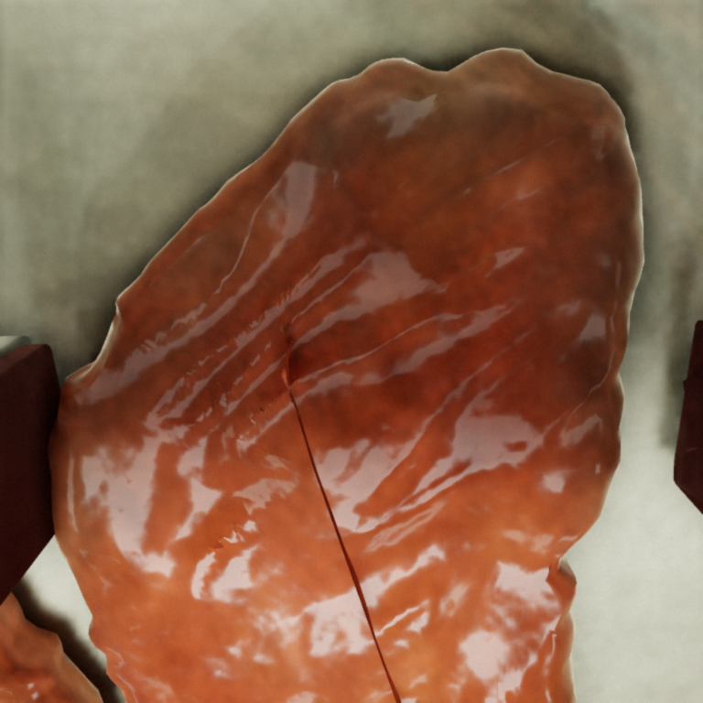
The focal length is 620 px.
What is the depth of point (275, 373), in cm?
6.9
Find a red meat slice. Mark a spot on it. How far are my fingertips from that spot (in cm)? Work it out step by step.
Where the fingertips would meet: at (367, 413), depth ≈ 7.6 cm
Red meat slice: at (412, 496), depth ≈ 7.1 cm
Ahead = object depth − fingertip depth = 7.1 − 7.6 = -0.5 cm
Right of the fingertips ≈ 0.5 cm
Down from the fingertips ≈ 0.9 cm
Straight-line distance = √(ahead² + right² + down²) = √((-0.5)² + 0.5² + 0.9²) = 1.1 cm
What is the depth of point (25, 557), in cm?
6.6
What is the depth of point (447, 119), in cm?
6.2
